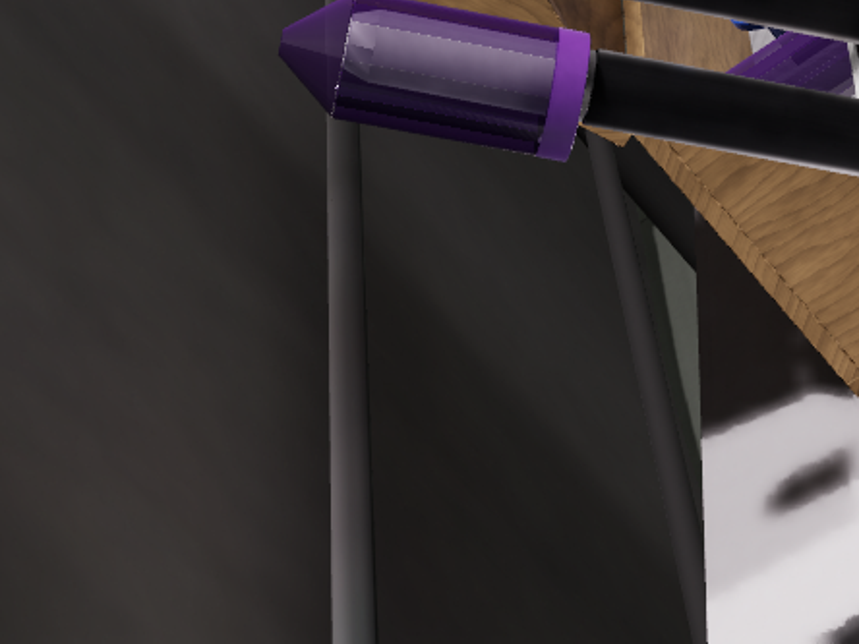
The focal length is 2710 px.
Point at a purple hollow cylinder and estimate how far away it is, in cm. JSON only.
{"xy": [393, 37], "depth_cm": 58.0}
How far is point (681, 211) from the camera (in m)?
2.205
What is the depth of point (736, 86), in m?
0.597
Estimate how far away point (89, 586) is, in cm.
116.1
